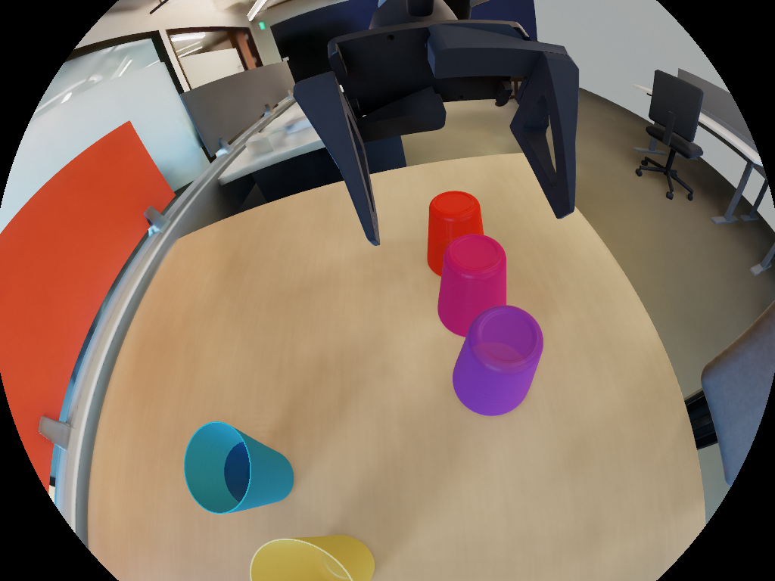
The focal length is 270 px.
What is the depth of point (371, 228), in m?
0.109
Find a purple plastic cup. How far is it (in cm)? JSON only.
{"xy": [512, 352], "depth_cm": 16.6}
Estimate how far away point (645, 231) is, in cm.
116.8
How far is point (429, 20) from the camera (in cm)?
8.8
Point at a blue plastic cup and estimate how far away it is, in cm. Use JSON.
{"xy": [233, 458], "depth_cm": 19.4}
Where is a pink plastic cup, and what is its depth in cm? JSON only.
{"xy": [477, 278], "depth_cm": 21.3}
